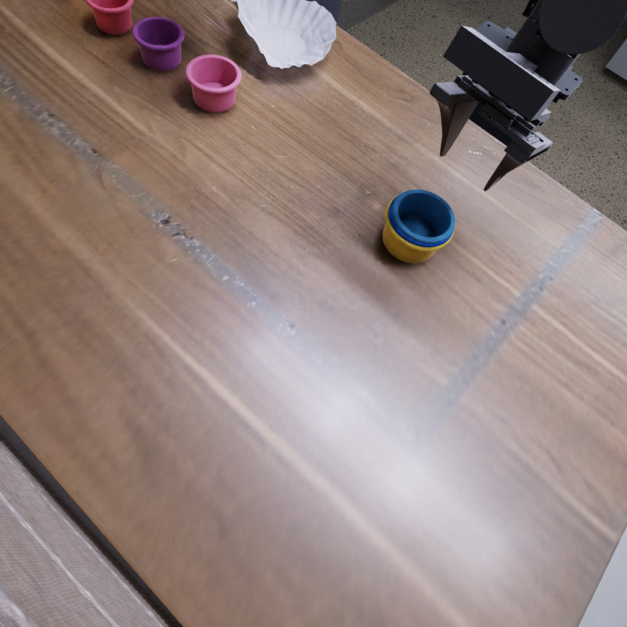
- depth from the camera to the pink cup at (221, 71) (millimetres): 682
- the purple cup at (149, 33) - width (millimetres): 54
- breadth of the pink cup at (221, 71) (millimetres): 63
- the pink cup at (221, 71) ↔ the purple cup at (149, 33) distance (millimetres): 123
